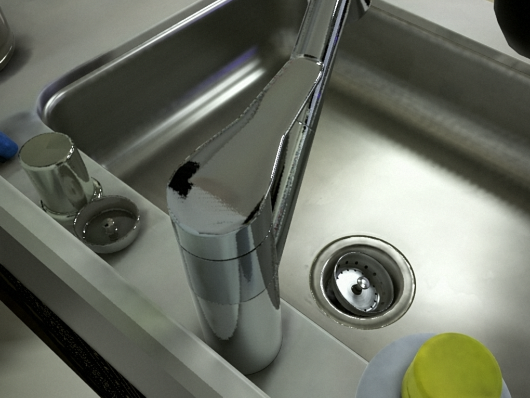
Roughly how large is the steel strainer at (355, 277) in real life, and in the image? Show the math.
True size ≈ 8.0 cm
Edge pixels: (337, 260), (386, 308)
Apparent size = √((386 - 337)² + (308 - 260)²) = 69 px
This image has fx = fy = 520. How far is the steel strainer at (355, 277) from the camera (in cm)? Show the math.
Depth = focal length × true size / apparent size = 520 × 8.0 / 69 = 60.3 cm
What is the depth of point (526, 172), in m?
0.704
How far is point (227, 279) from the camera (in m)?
0.277
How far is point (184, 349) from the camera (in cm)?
23.6
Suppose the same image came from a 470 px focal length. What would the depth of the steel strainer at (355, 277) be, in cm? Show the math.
Depth = focal length × true size / apparent size = 470 × 8.0 / 69 = 54.5 cm
